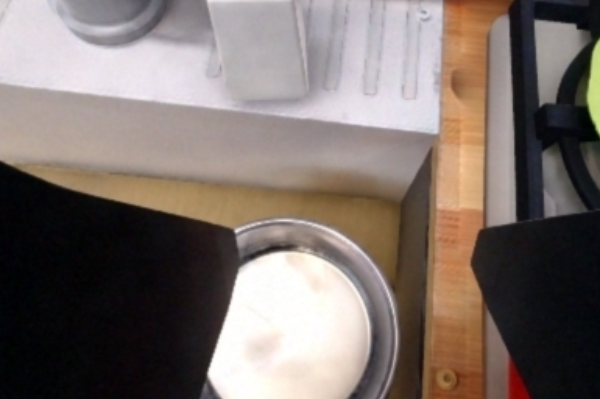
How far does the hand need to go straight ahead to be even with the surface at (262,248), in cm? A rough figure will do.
Approx. 8 centimetres.

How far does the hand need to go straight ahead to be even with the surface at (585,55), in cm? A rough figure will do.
Approx. 9 centimetres.

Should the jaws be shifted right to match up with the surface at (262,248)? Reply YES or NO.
NO

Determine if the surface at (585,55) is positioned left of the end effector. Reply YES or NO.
NO

